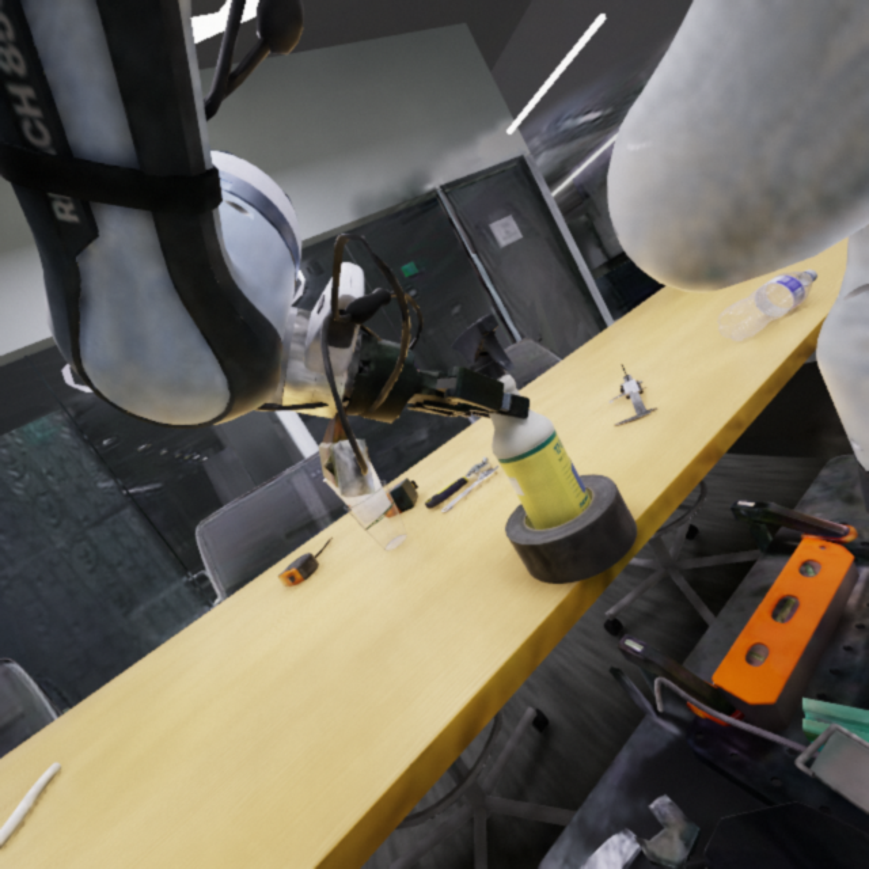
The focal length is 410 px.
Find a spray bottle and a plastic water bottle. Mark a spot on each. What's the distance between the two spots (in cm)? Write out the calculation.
Spray bottle: pixel (518, 441), depth ≈ 40.0 cm
Plastic water bottle: pixel (775, 298), depth ≈ 71.4 cm
Gap across the image ≈ 57.4 cm
Depth gap = 71.4 - 40.0 = 31.4 cm
Straight-line distance = √(gap across the image² + depth gap²) = √(57.4² + 31.4²) = 65.4 cm
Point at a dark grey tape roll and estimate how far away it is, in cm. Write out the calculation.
Position in the image: (569, 543)
Opposite edges: (520, 558), (627, 505)
Size in pixels = √((627 - 520)² + (558 - 505)²) = 119 px
True size ≈ 12.0 cm
Depth = focal length · true size / size in pixels = 410 · 12.0 / 119 = 41.3 cm
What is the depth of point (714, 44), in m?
0.149
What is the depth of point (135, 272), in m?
0.158
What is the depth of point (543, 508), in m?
0.414
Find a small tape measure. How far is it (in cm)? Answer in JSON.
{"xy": [303, 572], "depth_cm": 84.2}
